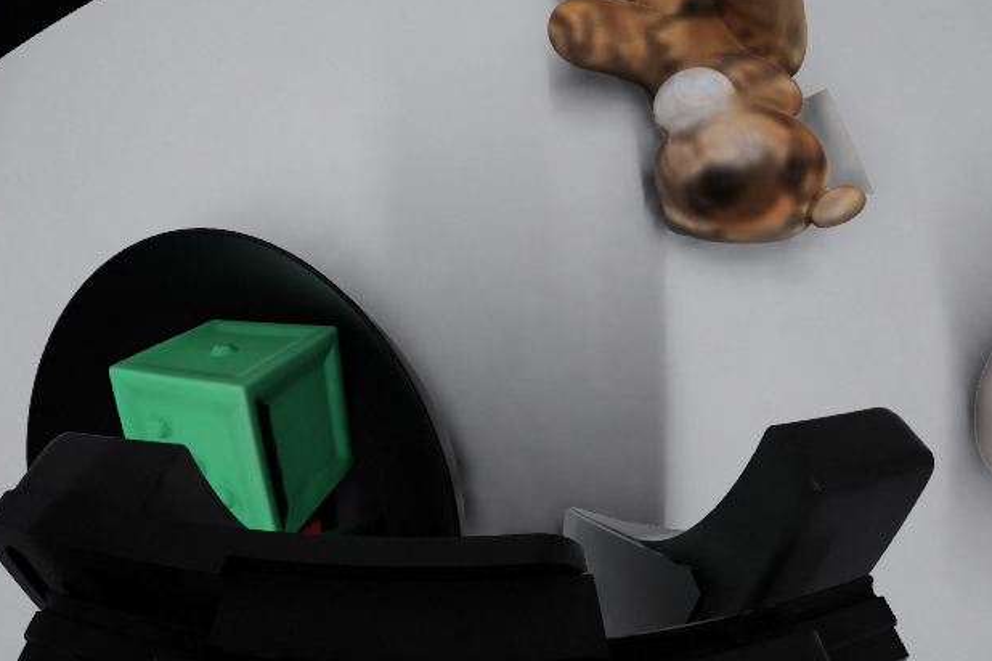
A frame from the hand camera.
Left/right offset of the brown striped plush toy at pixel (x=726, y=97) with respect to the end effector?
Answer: right 71 mm
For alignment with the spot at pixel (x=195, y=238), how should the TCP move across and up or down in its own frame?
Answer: left 84 mm / up 77 mm
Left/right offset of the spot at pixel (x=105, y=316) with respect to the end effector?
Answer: left 135 mm
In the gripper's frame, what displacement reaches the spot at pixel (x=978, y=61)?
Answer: right 237 mm / up 153 mm / forward 78 mm
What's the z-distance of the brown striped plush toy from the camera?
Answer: roughly 138 mm
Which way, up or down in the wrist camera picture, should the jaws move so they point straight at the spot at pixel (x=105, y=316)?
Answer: up
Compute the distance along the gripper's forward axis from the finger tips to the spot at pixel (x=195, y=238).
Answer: roughly 37 mm
